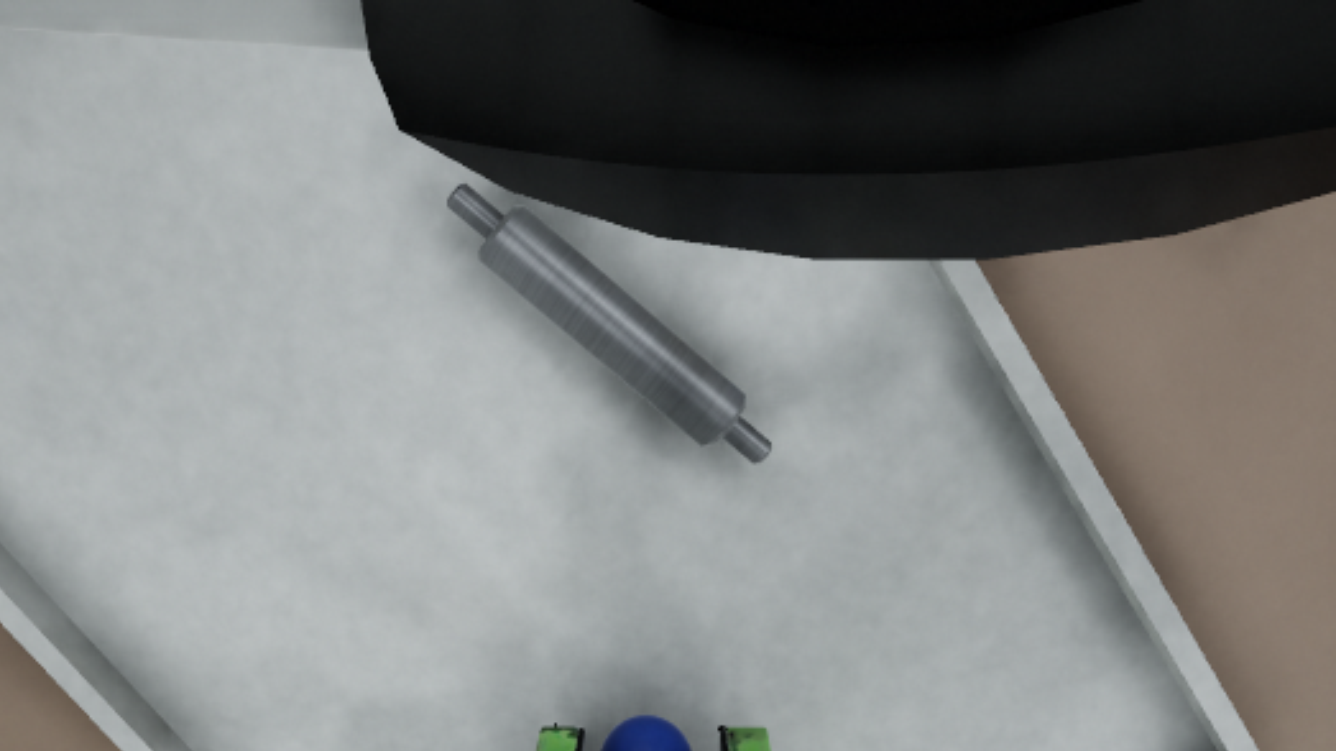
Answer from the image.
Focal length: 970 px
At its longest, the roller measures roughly 3 inches.
